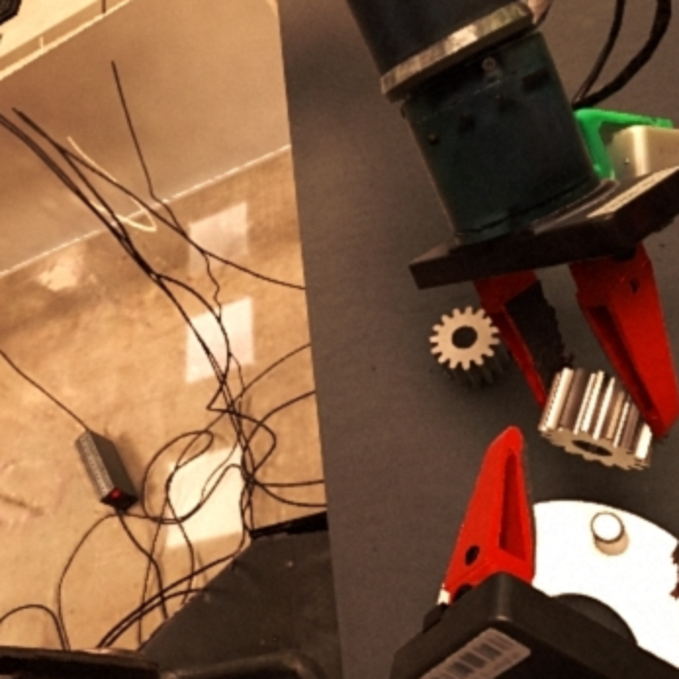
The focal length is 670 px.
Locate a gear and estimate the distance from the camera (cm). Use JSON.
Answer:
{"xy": [623, 439], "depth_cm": 26.5}

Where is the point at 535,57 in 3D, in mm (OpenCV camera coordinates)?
(68, -98, 234)

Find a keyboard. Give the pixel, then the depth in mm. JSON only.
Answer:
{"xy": [4, 2], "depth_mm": 1418}

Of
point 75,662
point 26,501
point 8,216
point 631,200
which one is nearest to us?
point 631,200

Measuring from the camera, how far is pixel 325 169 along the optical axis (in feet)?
1.832

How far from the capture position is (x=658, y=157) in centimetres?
27.8

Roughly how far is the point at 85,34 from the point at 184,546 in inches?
42.12

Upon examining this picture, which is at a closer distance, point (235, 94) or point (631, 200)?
point (631, 200)

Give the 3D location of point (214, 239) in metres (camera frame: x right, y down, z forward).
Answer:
(-0.370, -0.296, 1.938)

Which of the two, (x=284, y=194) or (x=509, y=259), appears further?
(x=284, y=194)

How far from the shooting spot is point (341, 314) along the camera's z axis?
1.581ft

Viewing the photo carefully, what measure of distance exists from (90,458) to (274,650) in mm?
818

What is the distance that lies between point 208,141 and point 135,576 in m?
0.975

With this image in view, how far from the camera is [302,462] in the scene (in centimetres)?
148.1

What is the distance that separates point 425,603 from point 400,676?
20.8 centimetres

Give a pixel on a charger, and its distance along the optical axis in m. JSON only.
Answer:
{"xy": [116, 476], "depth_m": 1.591}

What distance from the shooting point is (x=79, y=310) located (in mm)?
2046

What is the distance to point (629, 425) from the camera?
0.266 metres

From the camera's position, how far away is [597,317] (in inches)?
10.03

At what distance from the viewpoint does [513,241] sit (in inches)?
9.71
